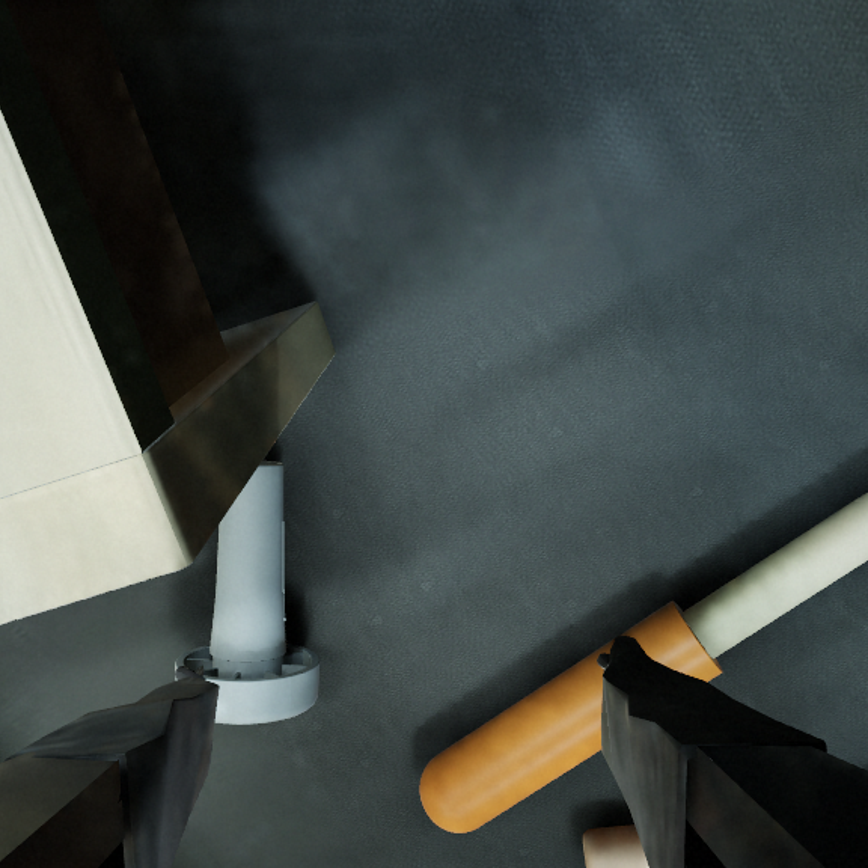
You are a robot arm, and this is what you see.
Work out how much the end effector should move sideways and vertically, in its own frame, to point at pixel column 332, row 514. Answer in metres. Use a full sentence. In the gripper's frame, pointing the fingers straight at pixel column 332, row 514 calls for a shift of 0.021 meters left and 0.027 meters down.
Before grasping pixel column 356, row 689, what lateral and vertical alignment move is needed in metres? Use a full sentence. Aiming the tool tip at pixel column 356, row 689 without moving forward requires 0.017 meters left and 0.073 meters down.
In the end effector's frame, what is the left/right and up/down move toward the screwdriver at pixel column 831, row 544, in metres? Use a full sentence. To center the screwdriver at pixel column 831, row 544 on the tool axis, the gripper moves 0.092 meters right and 0.026 meters down.
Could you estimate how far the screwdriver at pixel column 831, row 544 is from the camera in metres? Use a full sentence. The distance between the lens and the screwdriver at pixel column 831, row 544 is 0.215 meters.
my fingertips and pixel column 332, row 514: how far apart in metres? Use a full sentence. The gap from the gripper tips to pixel column 332, row 514 is around 0.103 meters.
